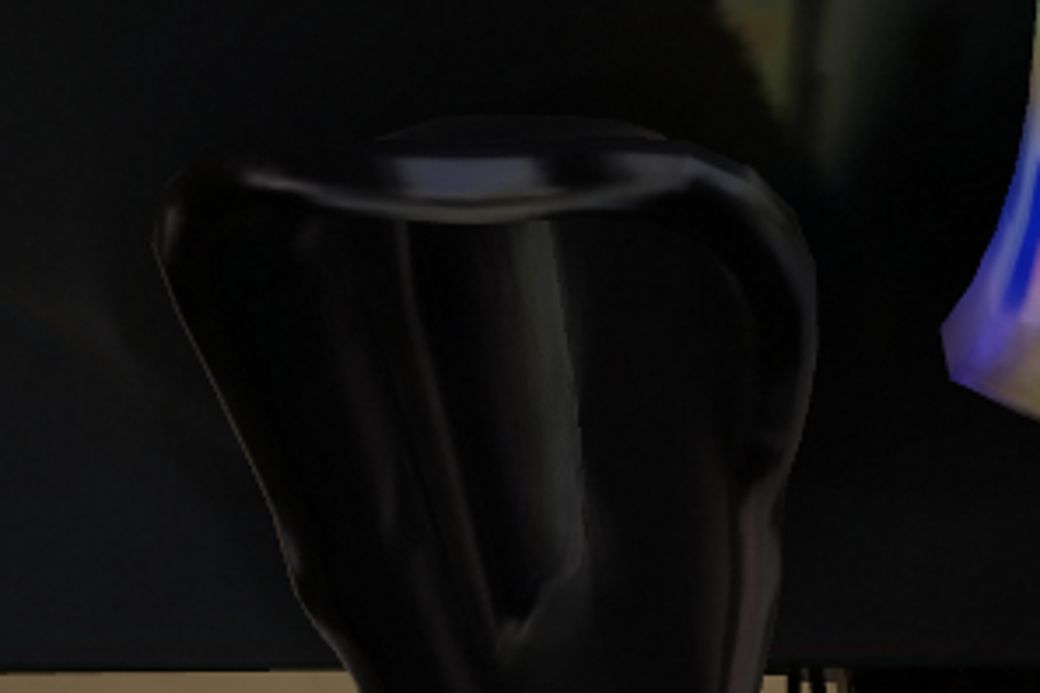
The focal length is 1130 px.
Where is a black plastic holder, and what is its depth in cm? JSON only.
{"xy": [604, 330], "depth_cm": 12.9}
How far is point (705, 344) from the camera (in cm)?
11.1
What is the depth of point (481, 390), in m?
0.135
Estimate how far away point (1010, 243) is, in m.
0.099
